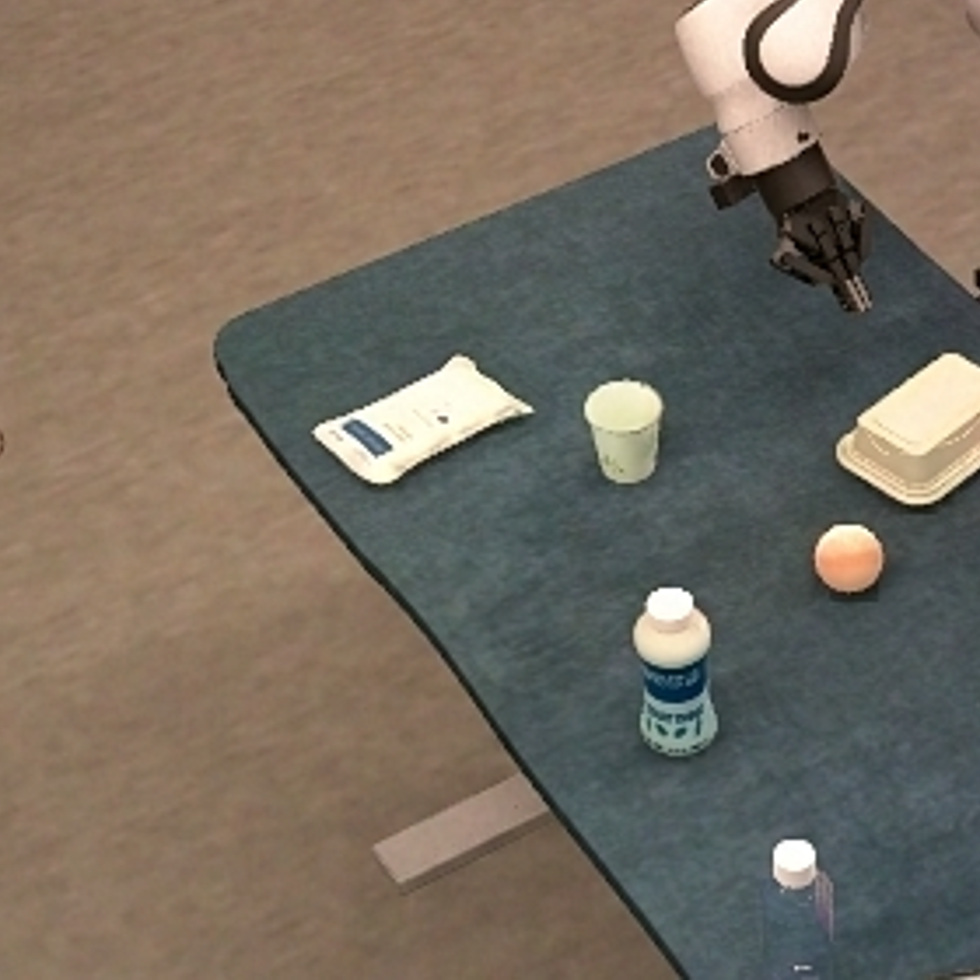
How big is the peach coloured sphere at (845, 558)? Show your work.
True size ≈ 6.2 cm
Opposite edges: (815, 558), (882, 558)
Size in pixels = 882 - 815 = 67 px
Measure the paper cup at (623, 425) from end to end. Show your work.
True size ≈ 10.0 cm
Opposite edges: (623, 382), (623, 482)
Size in pixels = 482 - 382 = 100 px
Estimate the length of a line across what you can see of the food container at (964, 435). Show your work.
True size ≈ 10.9 cm
Opposite edges: (899, 388), (967, 475)
Size in pixels = sqrt((967 - 899)^2 + (475 - 388)^2) = 110 px
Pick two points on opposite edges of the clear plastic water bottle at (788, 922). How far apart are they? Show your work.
True size ≈ 5.7 cm
Opposite edges: (763, 922), (833, 922)
Size in pixels = 833 - 763 = 70 px
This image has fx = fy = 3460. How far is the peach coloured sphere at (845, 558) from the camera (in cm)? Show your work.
Depth = focal length * true size / size in pixels = 3460 * 6.2 / 67 = 320.2 cm
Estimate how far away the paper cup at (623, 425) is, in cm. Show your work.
Depth = focal length * true size / size in pixels = 3460 * 10.0 / 100 = 346.0 cm
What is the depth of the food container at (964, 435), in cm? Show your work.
Depth = focal length * true size / size in pixels = 3460 * 10.9 / 110 = 342.9 cm
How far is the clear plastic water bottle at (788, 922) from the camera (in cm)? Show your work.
Depth = focal length * true size / size in pixels = 3460 * 5.7 / 70 = 281.7 cm
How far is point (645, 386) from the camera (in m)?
3.452
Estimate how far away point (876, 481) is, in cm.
340.3
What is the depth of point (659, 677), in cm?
311.6
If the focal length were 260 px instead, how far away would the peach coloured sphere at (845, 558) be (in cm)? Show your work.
Depth = focal length * true size / size in pixels = 260 * 6.2 / 67 = 24.1 cm
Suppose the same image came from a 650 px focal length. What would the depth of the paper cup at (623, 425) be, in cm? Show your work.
Depth = focal length * true size / size in pixels = 650 * 10.0 / 100 = 65.0 cm
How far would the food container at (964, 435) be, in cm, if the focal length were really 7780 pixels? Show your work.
Depth = focal length * true size / size in pixels = 7780 * 10.9 / 110 = 770.9 cm
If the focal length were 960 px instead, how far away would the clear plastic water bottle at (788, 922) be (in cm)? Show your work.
Depth = focal length * true size / size in pixels = 960 * 5.7 / 70 = 78.2 cm
